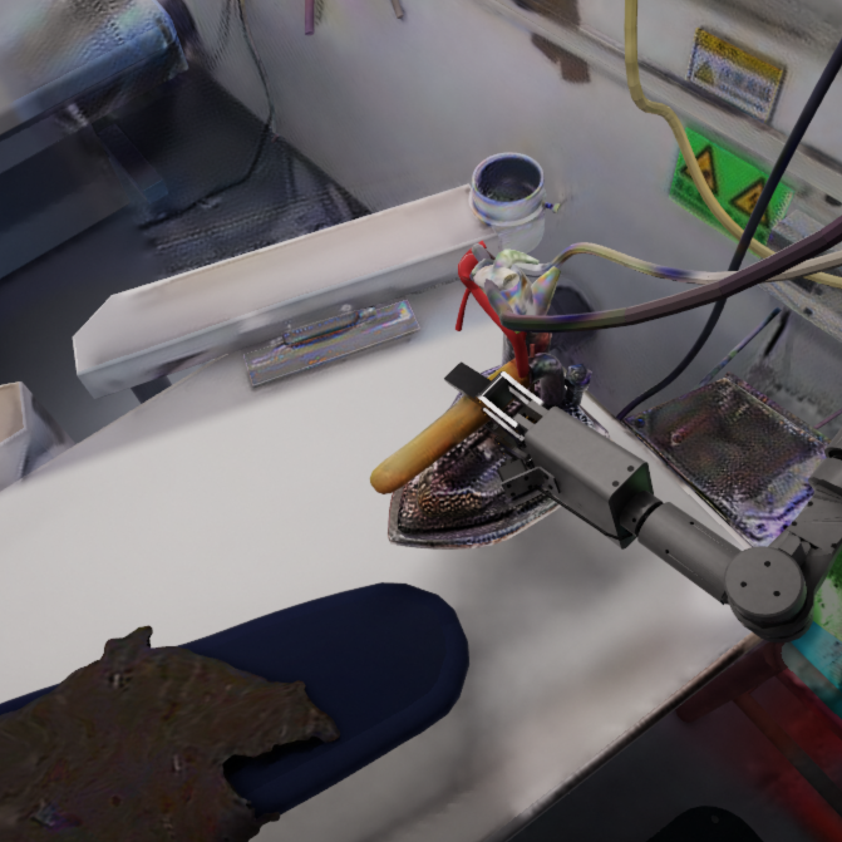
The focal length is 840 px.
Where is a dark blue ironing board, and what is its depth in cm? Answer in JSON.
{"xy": [374, 631], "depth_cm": 86.0}
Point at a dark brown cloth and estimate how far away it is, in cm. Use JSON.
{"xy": [92, 783], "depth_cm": 80.6}
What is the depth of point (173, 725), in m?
0.82
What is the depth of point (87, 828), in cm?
78.5
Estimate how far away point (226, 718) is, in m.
0.81
